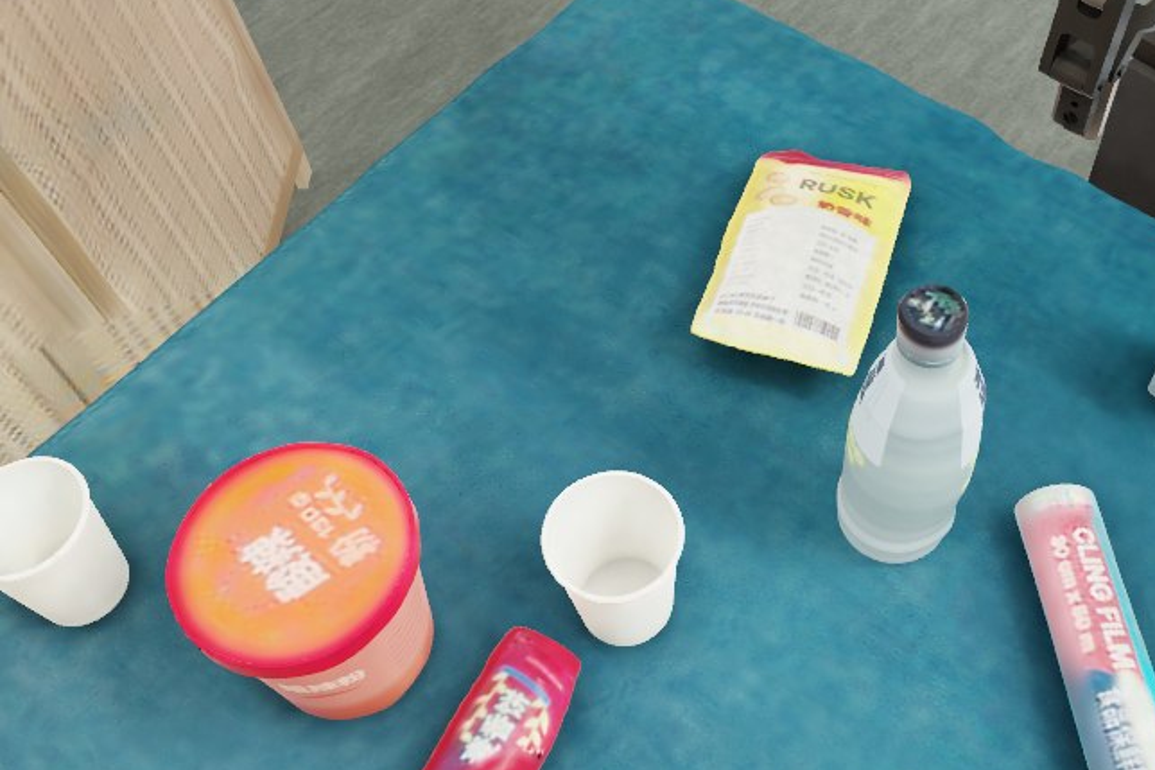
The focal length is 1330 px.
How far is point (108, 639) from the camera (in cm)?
73.5
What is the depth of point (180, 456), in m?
0.80
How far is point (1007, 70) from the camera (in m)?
1.99
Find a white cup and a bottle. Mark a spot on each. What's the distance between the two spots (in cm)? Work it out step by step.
White cup: at (598, 551), depth ≈ 73.2 cm
Bottle: at (895, 442), depth ≈ 63.3 cm
Offset in the image plane ≈ 16.3 cm
Depth offset = 73.2 - 63.3 = 9.9 cm
Distance = √(offset in the image plane² + depth offset²) = √(16.3² + 9.9²) = 19.1 cm
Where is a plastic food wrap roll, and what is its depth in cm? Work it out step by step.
Location: (1073, 600)
Edge pixels: (1065, 686), (1149, 660)
Size in pixels = √((1149 - 1065)² + (686 - 660)²) = 88 px
Actual size ≈ 4.3 cm
Distance = focal length × actual size / size in pixels = 1330 × 4.3 / 88 = 65.0 cm
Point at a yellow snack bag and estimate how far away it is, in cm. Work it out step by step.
Location: (766, 270)
Edge pixels: (726, 233), (883, 278)
Size in pixels = √((883 - 726)² + (278 - 233)²) = 163 px
Actual size ≈ 10.4 cm
Distance = focal length × actual size / size in pixels = 1330 × 10.4 / 163 = 84.9 cm
